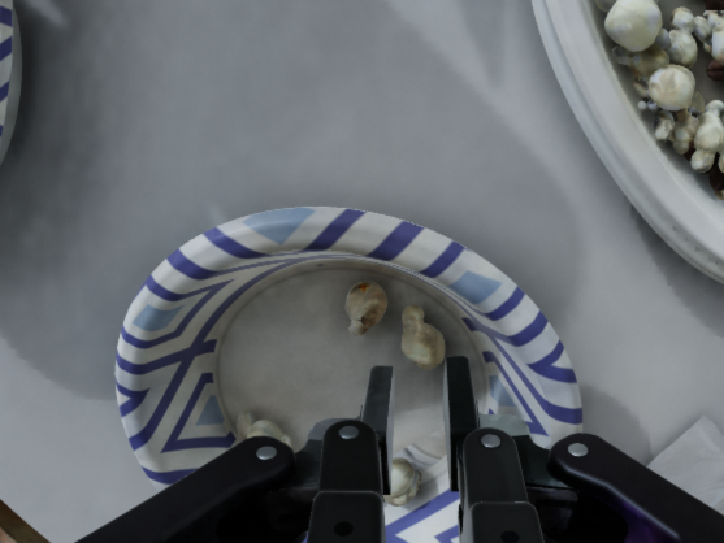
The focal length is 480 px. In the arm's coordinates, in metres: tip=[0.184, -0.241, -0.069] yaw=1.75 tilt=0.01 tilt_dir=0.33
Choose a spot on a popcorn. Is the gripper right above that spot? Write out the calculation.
Popcorn: at (413, 339)
Where the gripper would land: (419, 367)
Offset right in the image ≈ -0.002 m
Offset up in the image ≈ 0.013 m
Image right, in the arm's axes = (cos(yaw), sin(yaw)) = (cos(1.75), sin(1.75)) = (-0.178, 0.984)
Image up, in the arm's axes = (-sin(yaw), cos(yaw)) = (-0.984, -0.178)
Move = offset right * image right + offset up * image up = -0.002 * (-0.178, 0.984) + 0.013 * (-0.984, -0.178) = (-0.012, -0.004) m
Target = tip + move = (0.184, -0.241) + (-0.012, -0.004) = (0.172, -0.245) m
Length of the move = sqrt((-0.012)^2 + (-0.004)^2) = 0.013 m
Lined up (within 0.02 m)? 0.013 < 0.02, so yes
